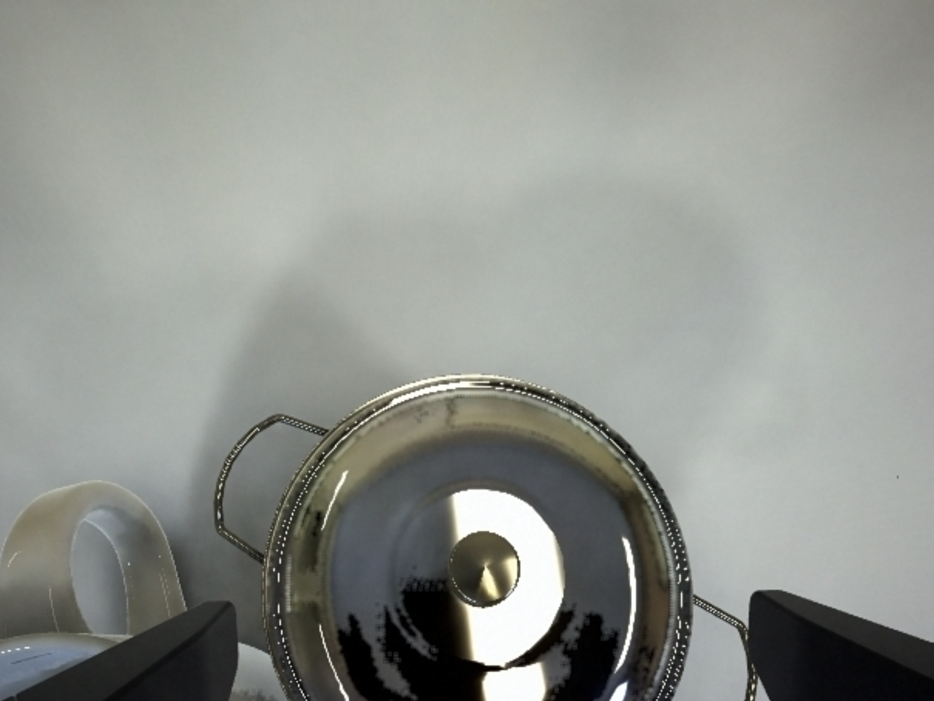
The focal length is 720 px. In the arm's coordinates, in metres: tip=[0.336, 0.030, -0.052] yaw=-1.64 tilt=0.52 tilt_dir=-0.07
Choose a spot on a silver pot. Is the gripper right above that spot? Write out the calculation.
Silver pot: pixel (229, 460)
Spot straight below the gripper: (476, 636)
Gap right in the picture ≈ -0.058 m
Gap up in the picture ≈ 0.042 m
Picture right, in the arm's axes = (cos(yaw), sin(yaw)) = (cos(-1.64), sin(-1.64)) = (-0.069, -0.998)
Picture up, in the arm's axes = (-sin(yaw), cos(yaw)) = (0.998, -0.069)
Move = gap right × picture right + gap up × picture up = -0.058 × (-0.069, -0.998) + 0.042 × (0.998, -0.069) = (0.046, 0.055) m
Target = tip + move = (0.336, 0.030) + (0.046, 0.055) = (0.382, 0.085) m
Length of the move = √(0.046² + 0.055²) = 0.072 m
Lined up (within 0.02 m)? 0.072 ≥ 0.02, so no
